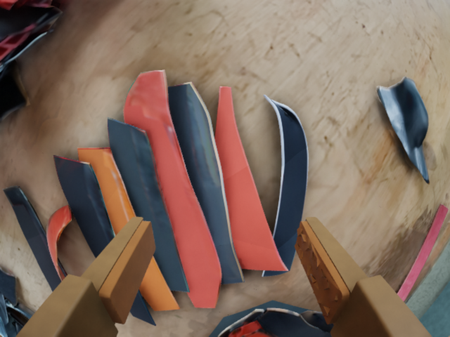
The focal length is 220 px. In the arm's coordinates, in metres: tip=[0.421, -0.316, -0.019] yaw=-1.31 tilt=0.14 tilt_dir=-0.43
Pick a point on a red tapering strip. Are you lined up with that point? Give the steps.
Red tapering strip: at (253, 222)
Going straight down, the gripper lands at: (214, 184)
Offset right in the image ~ 0.026 m
Offset up in the image ~ -0.027 m
Image right, in the arm's axes = (cos(yaw), sin(yaw)) = (cos(-1.31), sin(-1.31)) = (0.258, -0.966)
Image up, in the arm's axes = (-sin(yaw), cos(yaw)) = (0.966, 0.258)
Move = offset right * image right + offset up * image up = 0.026 * (0.258, -0.966) + (-0.027) * (0.966, 0.258) = (-0.019, -0.032) m
Target = tip + move = (0.421, -0.316) + (-0.019, -0.032) = (0.402, -0.348) m
Length of the move = sqrt((-0.019)**2 + (-0.032)**2) = 0.037 m
Lined up (within 0.02 m)? 0.037 >= 0.02, so no
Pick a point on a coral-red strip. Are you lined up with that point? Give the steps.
Coral-red strip: at (200, 272)
Going straight down, the gripper lands at: (214, 184)
Offset right in the image ~ -0.011 m
Offset up in the image ~ -0.074 m
Image right, in the arm's axes = (cos(yaw), sin(yaw)) = (cos(-1.31), sin(-1.31)) = (0.258, -0.966)
Image up, in the arm's axes = (-sin(yaw), cos(yaw)) = (0.966, 0.258)
Move = offset right * image right + offset up * image up = -0.011 * (0.258, -0.966) + (-0.074) * (0.966, 0.258) = (-0.074, -0.008) m
Target = tip + move = (0.421, -0.316) + (-0.074, -0.008) = (0.347, -0.324) m
Length of the move = sqrt((-0.074)**2 + (-0.008)**2) = 0.074 m
Lined up (within 0.02 m)? 0.074 >= 0.02, so no
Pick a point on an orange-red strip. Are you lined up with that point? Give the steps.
Orange-red strip: at (55, 229)
Going straight down, the gripper lands at: (214, 184)
Offset right in the image ~ -0.121 m
Offset up in the image ~ -0.033 m
Image right, in the arm's axes = (cos(yaw), sin(yaw)) = (cos(-1.31), sin(-1.31)) = (0.258, -0.966)
Image up, in the arm's axes = (-sin(yaw), cos(yaw)) = (0.966, 0.258)
Move = offset right * image right + offset up * image up = -0.121 * (0.258, -0.966) + (-0.033) * (0.966, 0.258) = (-0.063, 0.108) m
Target = tip + move = (0.421, -0.316) + (-0.063, 0.108) = (0.358, -0.208) m
Length of the move = sqrt((-0.063)**2 + 0.108**2) = 0.125 m
Lined up (within 0.02 m)? 0.125 >= 0.02, so no
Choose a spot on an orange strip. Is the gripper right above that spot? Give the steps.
Orange strip: at (117, 208)
Going straight down, the gripper lands at: (214, 184)
Offset right in the image ~ -0.070 m
Offset up in the image ~ -0.020 m
Image right, in the arm's axes = (cos(yaw), sin(yaw)) = (cos(-1.31), sin(-1.31)) = (0.258, -0.966)
Image up, in the arm's axes = (-sin(yaw), cos(yaw)) = (0.966, 0.258)
Move = offset right * image right + offset up * image up = -0.070 * (0.258, -0.966) + (-0.020) * (0.966, 0.258) = (-0.037, 0.062) m
Target = tip + move = (0.421, -0.316) + (-0.037, 0.062) = (0.384, -0.254) m
Length of the move = sqrt((-0.037)**2 + 0.062**2) = 0.072 m
Lined up (within 0.02 m)? 0.072 >= 0.02, so no
